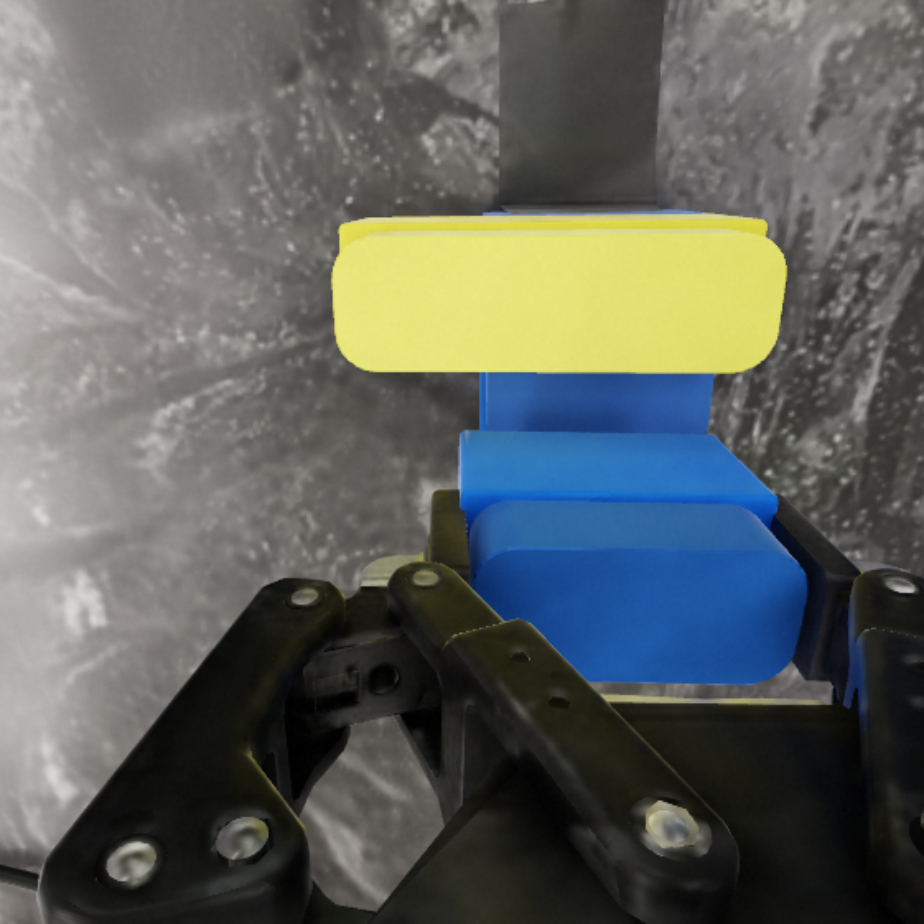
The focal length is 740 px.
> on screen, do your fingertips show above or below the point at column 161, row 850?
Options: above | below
above
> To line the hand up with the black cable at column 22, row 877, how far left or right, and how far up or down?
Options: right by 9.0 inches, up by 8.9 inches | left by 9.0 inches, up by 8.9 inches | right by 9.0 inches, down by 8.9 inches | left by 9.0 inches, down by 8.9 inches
left by 9.0 inches, down by 8.9 inches
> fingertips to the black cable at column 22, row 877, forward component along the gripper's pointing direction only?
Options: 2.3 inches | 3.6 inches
3.6 inches
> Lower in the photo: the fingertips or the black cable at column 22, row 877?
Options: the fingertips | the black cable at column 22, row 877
the black cable at column 22, row 877
